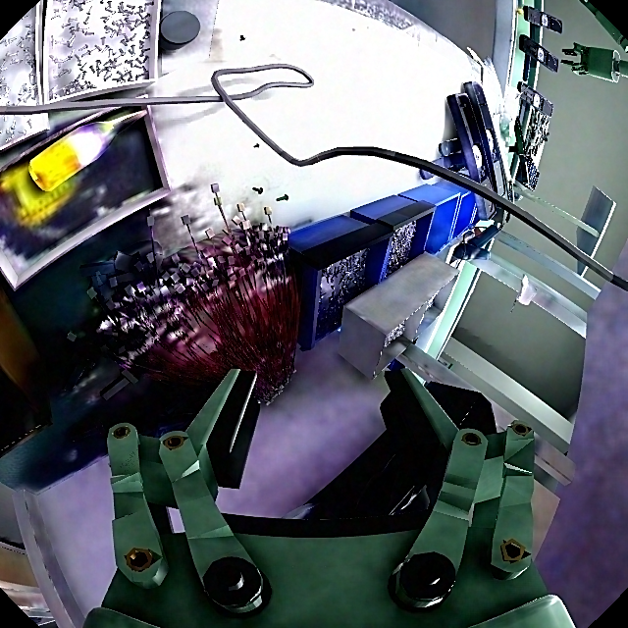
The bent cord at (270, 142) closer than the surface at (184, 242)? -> Yes.
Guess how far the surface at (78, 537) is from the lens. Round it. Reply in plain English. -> The range from the camera to the surface at (78, 537) is 18 centimetres.
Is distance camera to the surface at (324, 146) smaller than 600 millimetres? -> Yes.
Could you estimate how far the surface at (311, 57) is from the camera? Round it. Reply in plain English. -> The z-distance from the camera to the surface at (311, 57) is 19 centimetres.
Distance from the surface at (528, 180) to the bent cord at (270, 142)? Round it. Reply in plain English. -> The direct distance between the bent cord at (270, 142) and the surface at (528, 180) works out to 101 centimetres.
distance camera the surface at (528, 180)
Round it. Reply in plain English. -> From the lens, the surface at (528, 180) is about 72 centimetres away.
